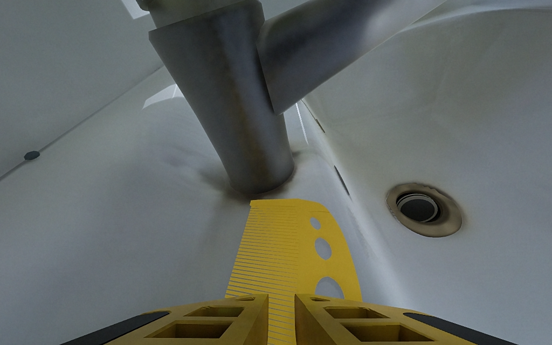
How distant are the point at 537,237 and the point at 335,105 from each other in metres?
0.254

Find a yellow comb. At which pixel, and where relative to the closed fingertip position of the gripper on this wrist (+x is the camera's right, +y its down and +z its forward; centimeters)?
(294,232), offset (0.8, -2.0, 2.3)

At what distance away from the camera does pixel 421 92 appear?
0.867 ft

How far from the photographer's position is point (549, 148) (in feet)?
0.547

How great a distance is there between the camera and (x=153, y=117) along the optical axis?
10.9 centimetres

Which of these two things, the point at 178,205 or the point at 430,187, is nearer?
the point at 178,205

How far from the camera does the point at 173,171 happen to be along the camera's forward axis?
0.330 feet

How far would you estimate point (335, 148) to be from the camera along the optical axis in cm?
24.7

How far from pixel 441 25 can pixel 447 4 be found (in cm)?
5.8

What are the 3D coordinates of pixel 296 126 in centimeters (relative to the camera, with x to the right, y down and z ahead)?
(1.9, -4.2, 15.0)

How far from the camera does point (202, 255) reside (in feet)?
0.282

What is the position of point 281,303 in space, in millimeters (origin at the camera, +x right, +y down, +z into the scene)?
(2, 52, 65)

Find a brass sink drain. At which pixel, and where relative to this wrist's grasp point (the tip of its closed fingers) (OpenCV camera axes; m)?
(452,220), offset (0.185, 0.001, 0.114)

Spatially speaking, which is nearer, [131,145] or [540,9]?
[131,145]

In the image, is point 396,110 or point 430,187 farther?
point 396,110

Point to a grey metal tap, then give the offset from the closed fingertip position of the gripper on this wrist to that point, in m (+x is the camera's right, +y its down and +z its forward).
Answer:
(195, 48), offset (-0.028, -0.091, -0.006)

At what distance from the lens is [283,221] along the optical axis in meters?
0.088

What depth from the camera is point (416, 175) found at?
0.715 ft

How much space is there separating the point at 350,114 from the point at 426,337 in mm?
304

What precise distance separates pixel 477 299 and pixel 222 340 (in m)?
0.213
